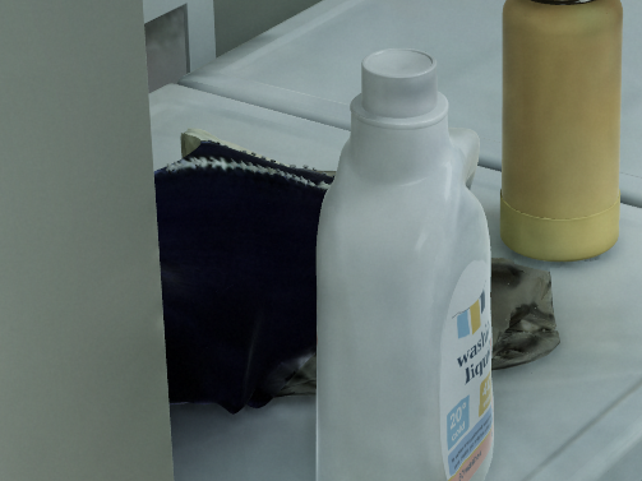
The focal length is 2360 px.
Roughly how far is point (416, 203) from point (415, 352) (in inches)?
3.53

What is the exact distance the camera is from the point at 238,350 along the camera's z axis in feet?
5.179

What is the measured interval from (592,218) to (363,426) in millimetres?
429

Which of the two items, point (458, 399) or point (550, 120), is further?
point (550, 120)

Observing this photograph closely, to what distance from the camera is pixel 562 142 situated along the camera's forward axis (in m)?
1.775

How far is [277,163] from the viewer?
169.2cm

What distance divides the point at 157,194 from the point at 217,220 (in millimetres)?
45

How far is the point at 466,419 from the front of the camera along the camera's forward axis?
148.4 centimetres

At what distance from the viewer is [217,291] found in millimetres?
1567

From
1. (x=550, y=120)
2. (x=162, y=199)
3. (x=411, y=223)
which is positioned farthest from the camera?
(x=550, y=120)

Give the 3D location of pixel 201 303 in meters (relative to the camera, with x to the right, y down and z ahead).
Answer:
(-0.079, 0.041, 1.547)

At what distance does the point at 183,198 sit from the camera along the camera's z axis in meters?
1.624

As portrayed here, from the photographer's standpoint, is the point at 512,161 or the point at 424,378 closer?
the point at 424,378

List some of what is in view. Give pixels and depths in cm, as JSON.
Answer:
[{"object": "yellow water bottle", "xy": [585, 50], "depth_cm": 174.3}, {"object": "white detergent bottle", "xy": [384, 379], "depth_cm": 142.7}]

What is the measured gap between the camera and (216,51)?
7.980 feet

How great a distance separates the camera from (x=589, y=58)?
5.730ft

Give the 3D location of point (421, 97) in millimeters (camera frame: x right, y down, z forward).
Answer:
(60, -85, 1411)

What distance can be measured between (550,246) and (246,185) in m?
0.289
